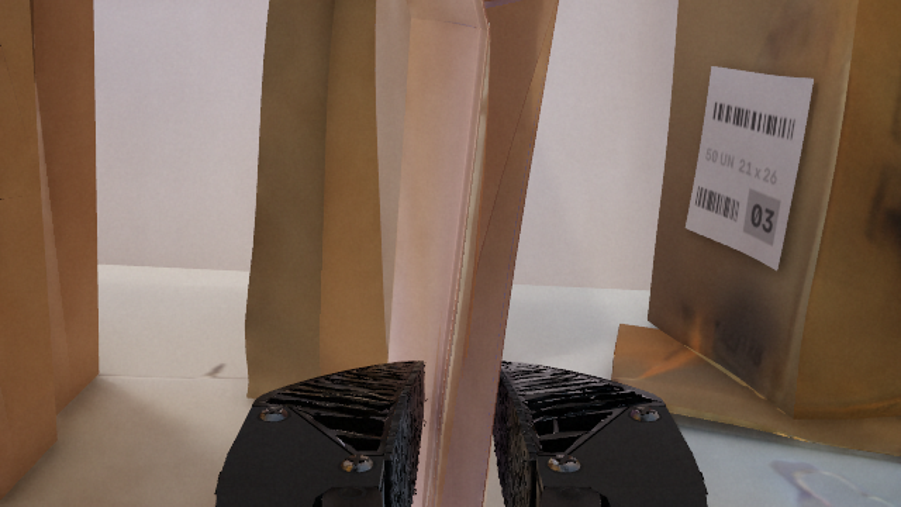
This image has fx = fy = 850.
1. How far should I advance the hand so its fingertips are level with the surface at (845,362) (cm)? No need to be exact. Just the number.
22
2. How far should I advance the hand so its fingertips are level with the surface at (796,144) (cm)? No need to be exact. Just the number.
25
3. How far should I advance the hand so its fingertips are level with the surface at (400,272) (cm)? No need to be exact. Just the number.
10
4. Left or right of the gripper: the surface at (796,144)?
right
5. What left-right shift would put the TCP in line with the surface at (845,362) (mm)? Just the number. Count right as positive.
196
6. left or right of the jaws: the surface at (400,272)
left
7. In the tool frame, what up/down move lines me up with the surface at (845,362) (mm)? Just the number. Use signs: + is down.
70
